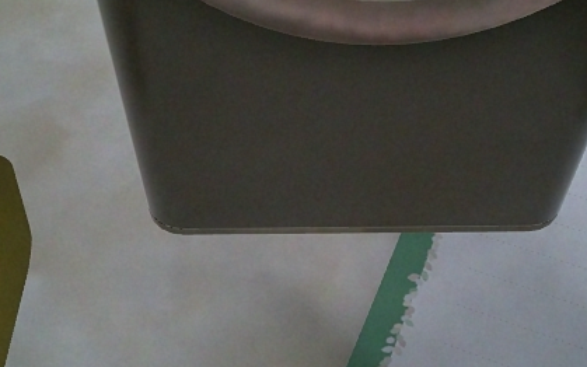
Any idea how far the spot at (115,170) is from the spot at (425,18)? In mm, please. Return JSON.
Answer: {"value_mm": 173}
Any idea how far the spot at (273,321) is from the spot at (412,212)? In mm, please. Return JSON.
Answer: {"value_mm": 108}
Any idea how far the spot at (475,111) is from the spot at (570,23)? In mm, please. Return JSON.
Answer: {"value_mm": 14}
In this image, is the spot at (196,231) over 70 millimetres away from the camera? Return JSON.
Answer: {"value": true}
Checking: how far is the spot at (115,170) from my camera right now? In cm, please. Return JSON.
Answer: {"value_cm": 22.8}
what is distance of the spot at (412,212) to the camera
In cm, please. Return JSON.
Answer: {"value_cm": 9.6}
